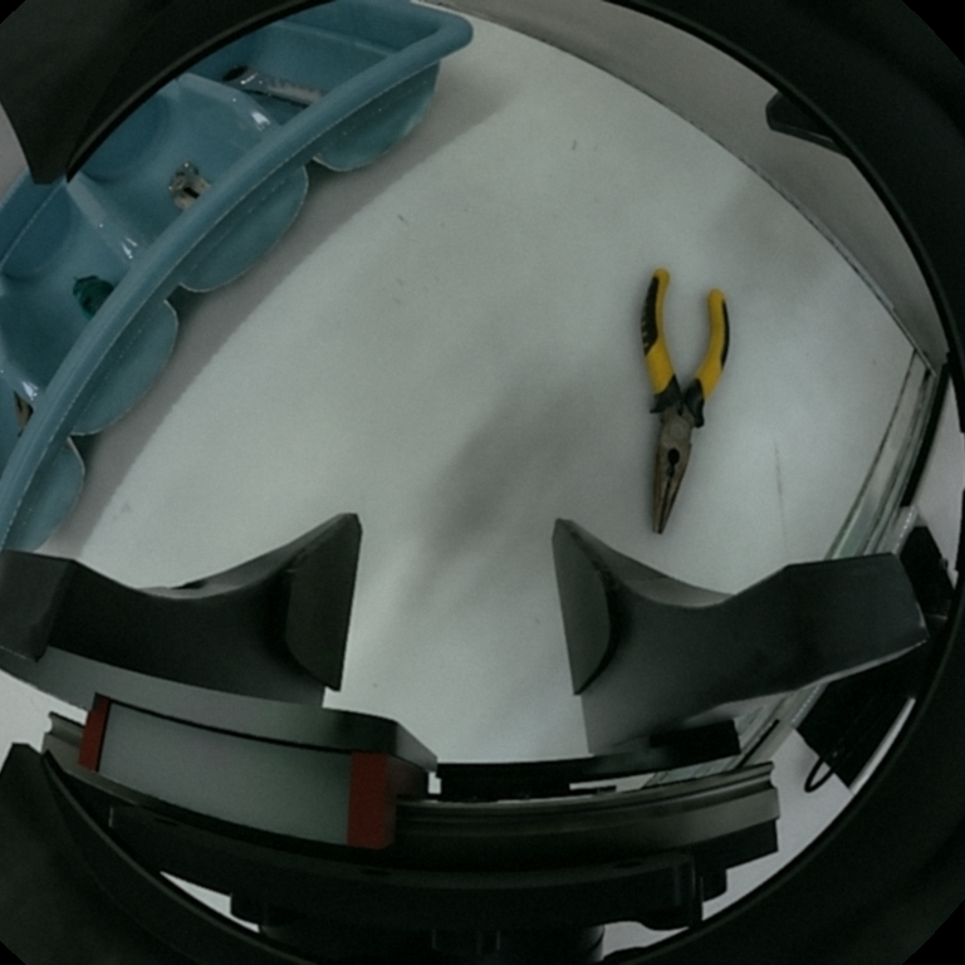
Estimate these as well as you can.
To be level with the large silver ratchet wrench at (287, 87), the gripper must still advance 33.9 cm.
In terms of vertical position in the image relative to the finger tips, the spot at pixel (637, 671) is further down.
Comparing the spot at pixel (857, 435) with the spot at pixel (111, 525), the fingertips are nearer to the spot at pixel (111, 525).
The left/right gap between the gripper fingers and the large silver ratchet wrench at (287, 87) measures 15.0 cm left.
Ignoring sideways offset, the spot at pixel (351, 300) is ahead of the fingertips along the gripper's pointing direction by 16.9 cm.
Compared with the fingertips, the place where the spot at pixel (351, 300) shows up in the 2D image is higher.
